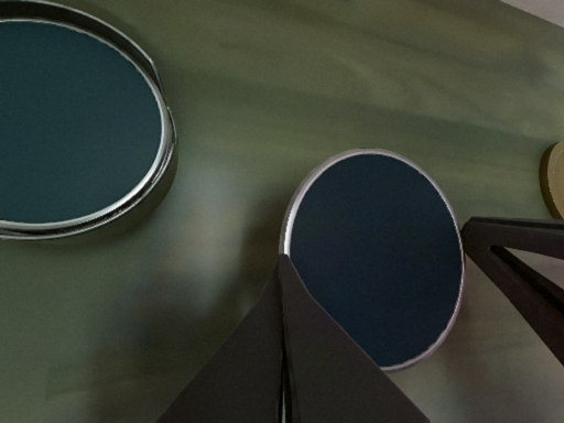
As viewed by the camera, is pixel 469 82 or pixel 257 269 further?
pixel 469 82

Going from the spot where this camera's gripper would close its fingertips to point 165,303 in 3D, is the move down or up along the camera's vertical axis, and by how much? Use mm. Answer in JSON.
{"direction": "down", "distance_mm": 33}

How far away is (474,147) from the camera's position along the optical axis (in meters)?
0.29

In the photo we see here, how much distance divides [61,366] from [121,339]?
0.099ft

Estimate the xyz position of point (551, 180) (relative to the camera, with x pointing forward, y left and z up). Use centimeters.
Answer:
(30.6, -29.3, 3.4)

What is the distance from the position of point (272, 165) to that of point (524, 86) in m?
0.34

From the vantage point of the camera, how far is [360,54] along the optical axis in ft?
0.83

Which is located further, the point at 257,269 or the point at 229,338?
the point at 257,269

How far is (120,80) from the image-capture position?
5.76 inches

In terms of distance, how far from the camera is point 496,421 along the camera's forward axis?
0.24 meters

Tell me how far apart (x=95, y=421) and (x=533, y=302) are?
0.23 m

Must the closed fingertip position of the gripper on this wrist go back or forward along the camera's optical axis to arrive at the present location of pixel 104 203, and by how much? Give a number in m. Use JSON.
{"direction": "forward", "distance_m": 0.019}

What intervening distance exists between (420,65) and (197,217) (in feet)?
0.85

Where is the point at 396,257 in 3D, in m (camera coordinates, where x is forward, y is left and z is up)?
(0.136, -0.055, -0.022)

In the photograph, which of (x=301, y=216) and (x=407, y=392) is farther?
(x=407, y=392)

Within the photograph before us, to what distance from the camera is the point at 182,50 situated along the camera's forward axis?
198mm

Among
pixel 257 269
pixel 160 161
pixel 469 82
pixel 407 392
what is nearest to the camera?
pixel 160 161

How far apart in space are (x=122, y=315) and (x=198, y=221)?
0.228 ft

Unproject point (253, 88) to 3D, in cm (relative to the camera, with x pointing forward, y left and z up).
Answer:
(21.3, 2.1, 9.3)

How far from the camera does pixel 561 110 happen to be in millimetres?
348

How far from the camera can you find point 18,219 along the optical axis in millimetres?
122

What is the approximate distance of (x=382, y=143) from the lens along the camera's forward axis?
247mm

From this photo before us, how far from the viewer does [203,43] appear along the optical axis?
0.670ft

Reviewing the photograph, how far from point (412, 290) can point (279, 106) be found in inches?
6.26

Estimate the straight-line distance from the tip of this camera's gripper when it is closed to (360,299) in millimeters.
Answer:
40

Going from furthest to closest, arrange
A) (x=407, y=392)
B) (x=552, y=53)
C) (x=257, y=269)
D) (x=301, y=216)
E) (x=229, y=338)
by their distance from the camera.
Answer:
(x=552, y=53) > (x=407, y=392) > (x=257, y=269) > (x=301, y=216) > (x=229, y=338)

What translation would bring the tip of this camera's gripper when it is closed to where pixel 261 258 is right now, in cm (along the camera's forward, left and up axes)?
(8.1, 1.4, -1.0)
